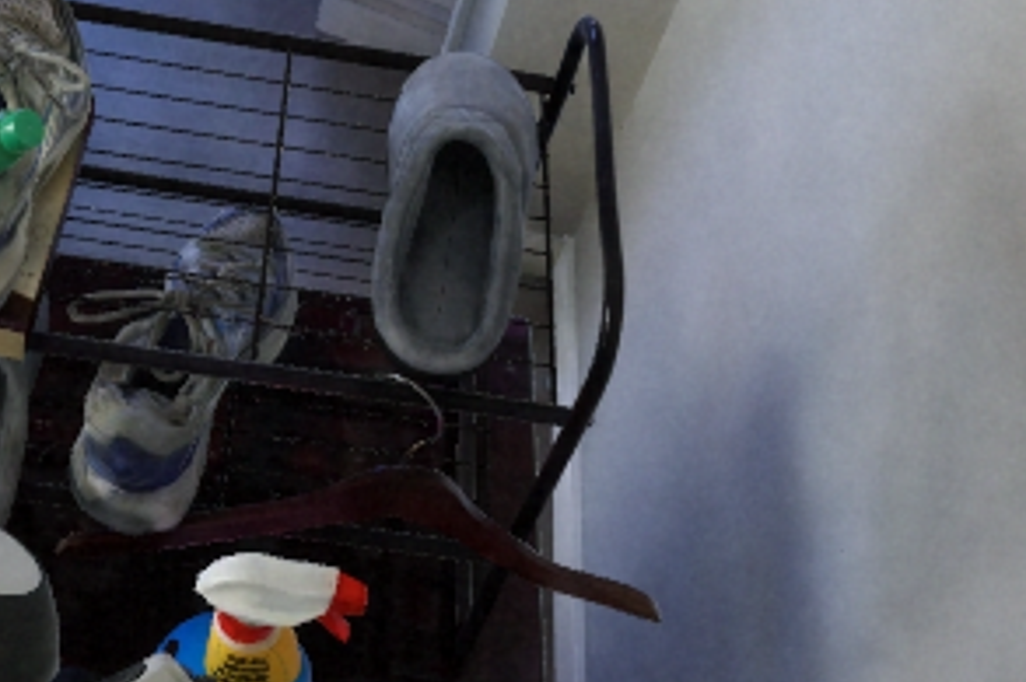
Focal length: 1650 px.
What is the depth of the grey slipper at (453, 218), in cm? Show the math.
Real size ≈ 9.0 cm
Endpoints: (381, 211), (524, 225)
Size in pixels = √((524 − 381)² + (225 − 211)²) = 144 px
Depth = focal length × real size / size in pixels = 1650 × 9.0 / 144 = 103.1 cm
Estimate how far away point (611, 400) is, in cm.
210.6
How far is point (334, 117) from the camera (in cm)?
266.7
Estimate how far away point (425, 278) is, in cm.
103.3
